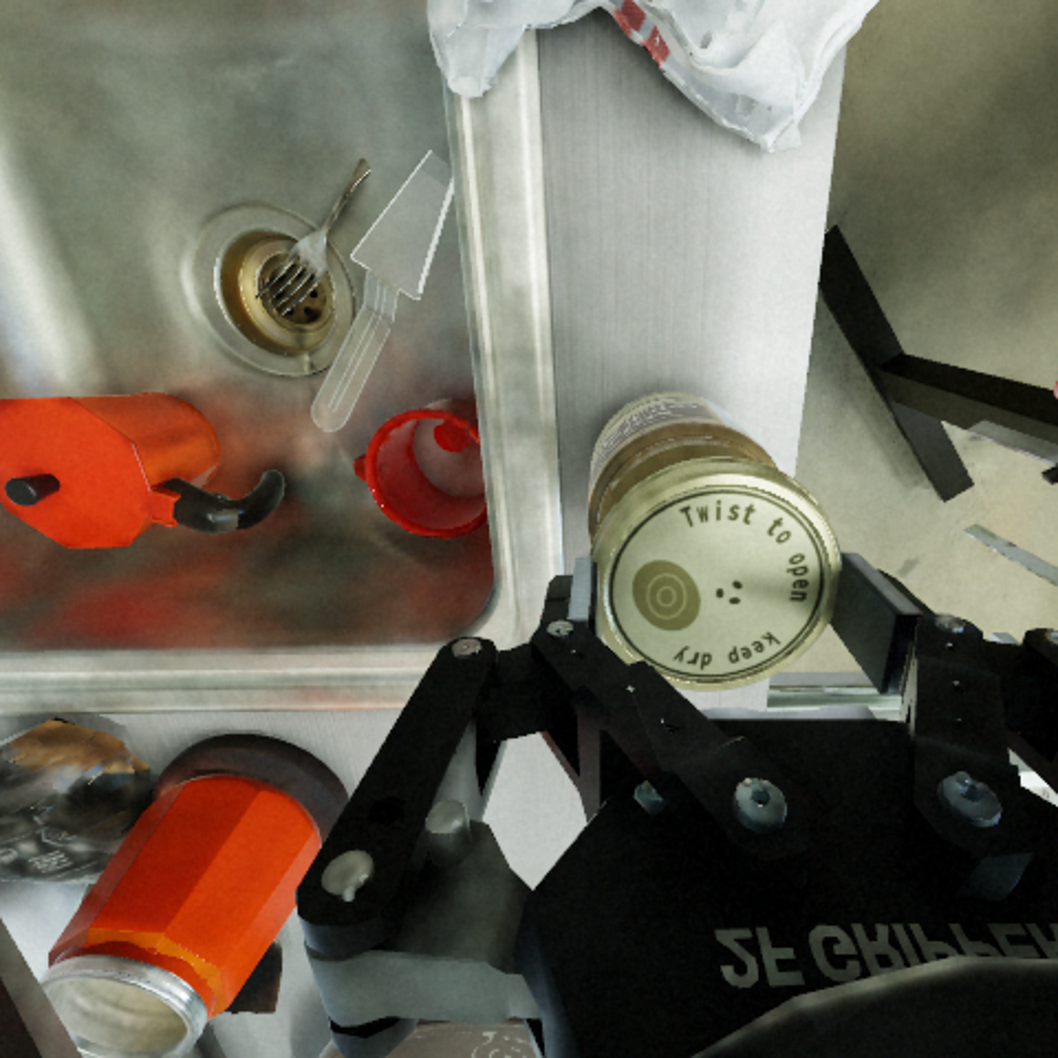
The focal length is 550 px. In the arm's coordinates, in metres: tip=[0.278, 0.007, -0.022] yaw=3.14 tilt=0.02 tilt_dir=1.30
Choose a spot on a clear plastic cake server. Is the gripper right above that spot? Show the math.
Clear plastic cake server: pixel (400, 250)
Where the gripper would land: (697, 547)
Offset right in the image ≈ -0.169 m
Offset up in the image ≈ 0.109 m
Image right, in the arm's axes = (cos(yaw), sin(yaw)) = (cos(3.14), sin(3.14)) = (-1.000, 0.002)
Image up, in the arm's axes = (-sin(yaw), cos(yaw)) = (-0.002, -1.000)
Move = offset right · image right + offset up · image up = -0.169 · (-1.000, 0.002) + 0.109 · (-0.002, -1.000) = (0.169, -0.109) m
Goal = tip + move = (0.278, 0.007) + (0.169, -0.109) = (0.447, -0.102) m
Distance to move = √(0.169² + (-0.109)²) = 0.201 m
Lined up (within 0.02 m)? 0.201 ≥ 0.02, so no
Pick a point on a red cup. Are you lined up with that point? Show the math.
Red cup: pixel (391, 470)
Where the gripper would land: (697, 547)
Offset right in the image ≈ -0.187 m
Offset up in the image ≈ -0.036 m (measured parallel to the ground, though from here the point appears above the landing spot)
Image right, in the arm's axes = (cos(yaw), sin(yaw)) = (cos(3.14), sin(3.14)) = (-1.000, 0.002)
Image up, in the arm's axes = (-sin(yaw), cos(yaw)) = (-0.002, -1.000)
Move = offset right · image right + offset up · image up = -0.187 · (-1.000, 0.002) + (-0.036) · (-0.002, -1.000) = (0.187, 0.036) m
Goal = tip + move = (0.278, 0.007) + (0.187, 0.036) = (0.465, 0.043) m
Distance to move = √(0.187² + 0.036²) = 0.190 m
Lined up (within 0.02 m)? 0.190 ≥ 0.02, so no
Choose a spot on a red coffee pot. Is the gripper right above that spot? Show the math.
Red coffee pot: pixel (133, 479)
Where the gripper would land: (697, 547)
Offset right in the image ≈ -0.335 m
Offset up in the image ≈ -0.027 m (measured parallel to the ground, though from here the point appears above the landing spot)
Image right, in the arm's axes = (cos(yaw), sin(yaw)) = (cos(3.14), sin(3.14)) = (-1.000, 0.002)
Image up, in the arm's axes = (-sin(yaw), cos(yaw)) = (-0.002, -1.000)
Move = offset right · image right + offset up · image up = -0.335 · (-1.000, 0.002) + (-0.027) · (-0.002, -1.000) = (0.335, 0.026) m
Goal = tip + move = (0.278, 0.007) + (0.335, 0.026) = (0.613, 0.033) m
Distance to move = √(0.335² + 0.026²) = 0.336 m
Lined up (within 0.02 m)? 0.336 ≥ 0.02, so no
